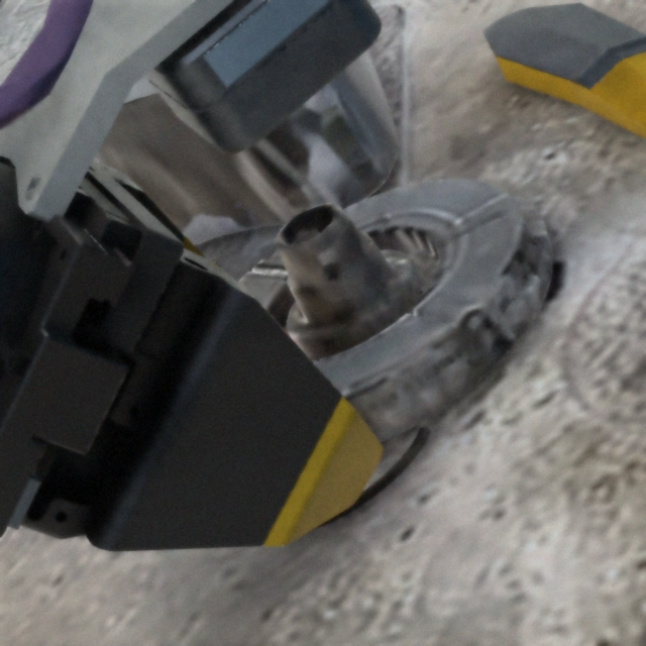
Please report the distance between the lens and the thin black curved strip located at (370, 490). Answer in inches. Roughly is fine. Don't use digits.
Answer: eighteen inches
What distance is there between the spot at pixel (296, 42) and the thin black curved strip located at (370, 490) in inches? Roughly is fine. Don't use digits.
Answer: five inches
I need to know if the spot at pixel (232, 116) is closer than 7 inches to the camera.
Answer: no
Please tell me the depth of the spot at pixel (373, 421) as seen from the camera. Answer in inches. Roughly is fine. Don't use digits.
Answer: nineteen inches
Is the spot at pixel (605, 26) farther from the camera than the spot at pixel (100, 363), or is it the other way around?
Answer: the spot at pixel (605, 26)
